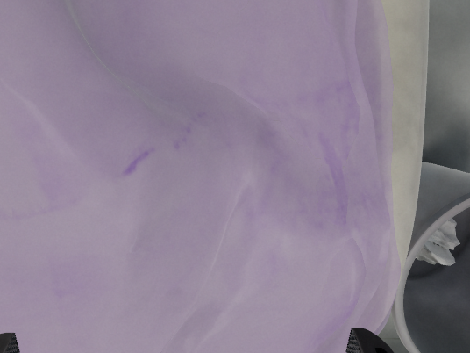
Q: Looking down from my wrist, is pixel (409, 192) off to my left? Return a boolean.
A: false
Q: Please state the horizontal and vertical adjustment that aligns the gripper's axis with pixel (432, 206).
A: The gripper should go 25.2 centimeters to the right and 16.5 centimeters down.
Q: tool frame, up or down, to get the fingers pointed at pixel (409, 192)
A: To aim directly at pixel (409, 192), the end effector must shift, in its own frame, down.
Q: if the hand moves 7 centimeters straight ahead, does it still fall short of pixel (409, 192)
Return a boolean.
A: true
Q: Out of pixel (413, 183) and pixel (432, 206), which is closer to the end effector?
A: Closest is pixel (413, 183).
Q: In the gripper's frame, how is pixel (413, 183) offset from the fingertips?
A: The hand-frame displacement from the fingertips to pixel (413, 183) is 11.6 centimeters to the right, 1.8 centimeters down and 12.2 centimeters forward.
